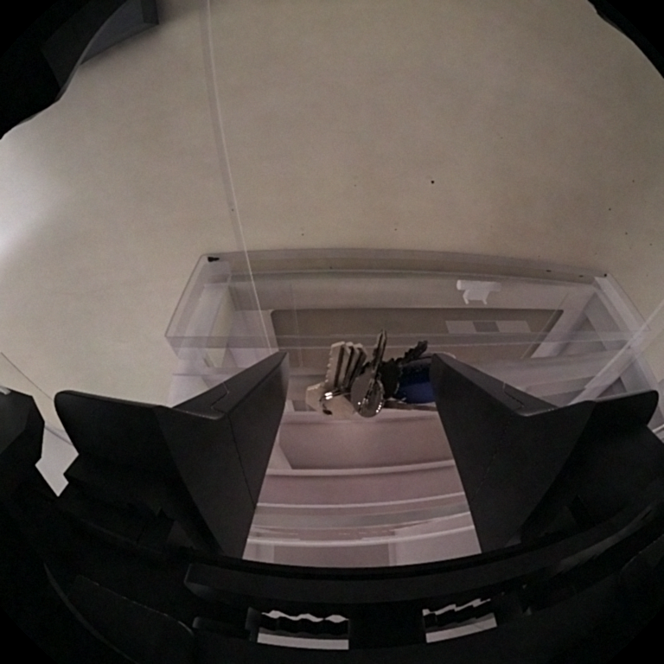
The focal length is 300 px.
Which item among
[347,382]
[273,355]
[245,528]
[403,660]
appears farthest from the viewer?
[347,382]

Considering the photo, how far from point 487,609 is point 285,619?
0.125 ft

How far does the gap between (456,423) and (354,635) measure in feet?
0.228

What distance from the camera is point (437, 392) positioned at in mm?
99

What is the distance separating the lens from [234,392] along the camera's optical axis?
0.232ft

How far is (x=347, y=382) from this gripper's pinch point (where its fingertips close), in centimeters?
1.4

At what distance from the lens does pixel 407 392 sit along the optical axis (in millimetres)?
129

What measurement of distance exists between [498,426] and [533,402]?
0.037ft

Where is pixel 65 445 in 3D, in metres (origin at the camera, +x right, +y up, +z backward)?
(-0.702, -0.299, -0.515)

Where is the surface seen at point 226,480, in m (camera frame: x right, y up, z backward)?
(-0.024, -0.033, -0.058)

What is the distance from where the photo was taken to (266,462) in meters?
0.084

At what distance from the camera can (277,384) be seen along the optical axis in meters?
0.093

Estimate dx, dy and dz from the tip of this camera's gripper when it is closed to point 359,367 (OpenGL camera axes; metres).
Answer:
(0.000, -0.001, -0.006)

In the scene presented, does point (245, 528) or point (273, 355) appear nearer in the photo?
point (245, 528)

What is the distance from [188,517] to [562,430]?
75 mm

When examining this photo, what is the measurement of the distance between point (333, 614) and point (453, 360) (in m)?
0.087

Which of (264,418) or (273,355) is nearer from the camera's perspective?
(264,418)

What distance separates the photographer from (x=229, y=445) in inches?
2.36

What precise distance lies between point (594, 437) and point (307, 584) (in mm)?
54

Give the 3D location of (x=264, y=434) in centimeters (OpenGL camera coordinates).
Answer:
(-2.0, -3.0, -8.2)

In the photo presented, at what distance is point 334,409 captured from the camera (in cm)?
13.5

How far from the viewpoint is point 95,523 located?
3.3 centimetres

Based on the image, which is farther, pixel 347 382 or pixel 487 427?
pixel 347 382

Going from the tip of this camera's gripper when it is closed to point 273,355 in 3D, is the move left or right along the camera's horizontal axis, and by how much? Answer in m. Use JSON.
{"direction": "left", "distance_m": 0.031}

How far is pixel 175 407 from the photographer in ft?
0.197

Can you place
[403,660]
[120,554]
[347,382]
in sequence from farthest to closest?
1. [347,382]
2. [120,554]
3. [403,660]
